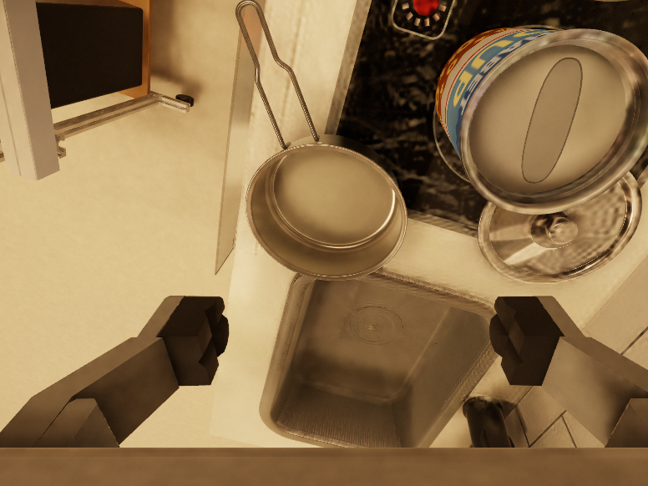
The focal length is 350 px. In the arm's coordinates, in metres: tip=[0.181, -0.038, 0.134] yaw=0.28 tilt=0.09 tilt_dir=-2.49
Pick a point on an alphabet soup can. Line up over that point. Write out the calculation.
Alphabet soup can: pixel (574, 99)
Going straight down, the gripper lands at: (372, 162)
Offset right in the image ≈ 0.075 m
Offset up in the image ≈ 0.050 m
Image right, in the arm's axes = (cos(yaw), sin(yaw)) = (cos(0.28), sin(0.28)) = (0.961, 0.276)
Image up, in the arm's axes = (-sin(yaw), cos(yaw)) = (-0.276, 0.961)
Move = offset right × image right + offset up × image up = 0.075 × (0.961, 0.276) + 0.050 × (-0.276, 0.961) = (0.058, 0.069) m
New position = tip + move = (0.181, -0.038) + (0.058, 0.069) = (0.239, 0.031) m
Distance to move = √(0.058² + 0.069²) = 0.090 m
Lined up before moving (within 0.02 m)? 0.090 ≥ 0.02, so no
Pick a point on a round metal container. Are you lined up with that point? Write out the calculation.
Round metal container: pixel (306, 220)
Going straight down, the gripper lands at: (372, 162)
Offset right in the image ≈ -0.044 m
Offset up in the image ≈ -0.046 m
Image right, in the arm's axes = (cos(yaw), sin(yaw)) = (cos(0.28), sin(0.28)) = (0.961, 0.276)
Image up, in the arm's axes = (-sin(yaw), cos(yaw)) = (-0.276, 0.961)
Move = offset right × image right + offset up × image up = -0.044 × (0.961, 0.276) + (-0.046) × (-0.276, 0.961) = (-0.030, -0.056) m
New position = tip + move = (0.181, -0.038) + (-0.030, -0.056) = (0.151, -0.094) m
Distance to move = √((-0.030)² + (-0.056)²) = 0.064 m
Lined up (within 0.02 m)? 0.064 ≥ 0.02, so no
